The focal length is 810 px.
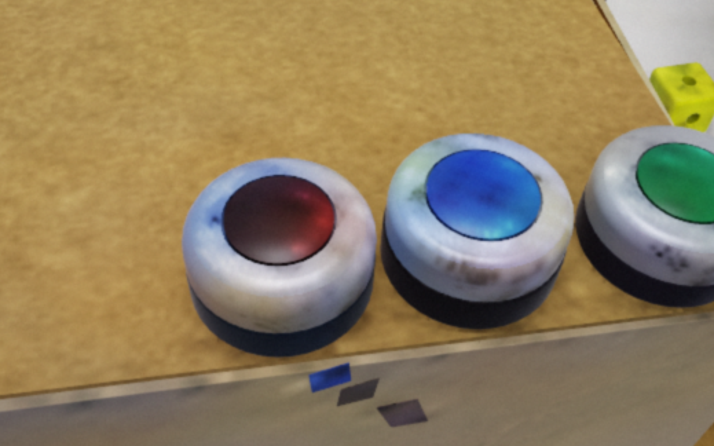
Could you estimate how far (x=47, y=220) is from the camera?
1.097ft

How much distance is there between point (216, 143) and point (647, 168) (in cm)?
18.4

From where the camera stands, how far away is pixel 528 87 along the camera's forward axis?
397 mm

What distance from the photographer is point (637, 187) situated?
0.31 metres

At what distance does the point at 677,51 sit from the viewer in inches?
22.96

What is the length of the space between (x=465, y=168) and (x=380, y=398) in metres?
0.10

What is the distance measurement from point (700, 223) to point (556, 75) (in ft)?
0.43

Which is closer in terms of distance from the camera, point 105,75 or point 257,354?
point 257,354

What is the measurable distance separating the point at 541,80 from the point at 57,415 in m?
0.27

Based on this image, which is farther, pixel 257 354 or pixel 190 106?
pixel 190 106

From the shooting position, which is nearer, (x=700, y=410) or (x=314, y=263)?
(x=314, y=263)

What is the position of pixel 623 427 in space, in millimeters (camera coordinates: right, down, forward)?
(130, 99, 395)

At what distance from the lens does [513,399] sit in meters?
0.35

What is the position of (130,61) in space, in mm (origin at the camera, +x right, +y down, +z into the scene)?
(-111, -79, 397)

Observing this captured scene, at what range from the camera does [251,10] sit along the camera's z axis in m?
0.43

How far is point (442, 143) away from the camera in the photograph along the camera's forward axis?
1.036 feet

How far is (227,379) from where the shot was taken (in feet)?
0.97

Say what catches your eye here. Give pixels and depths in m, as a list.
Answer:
- blue button [494,207]: 0.294 m
- dark red button [278,212]: 0.289 m
- green button [702,185]: 0.308 m
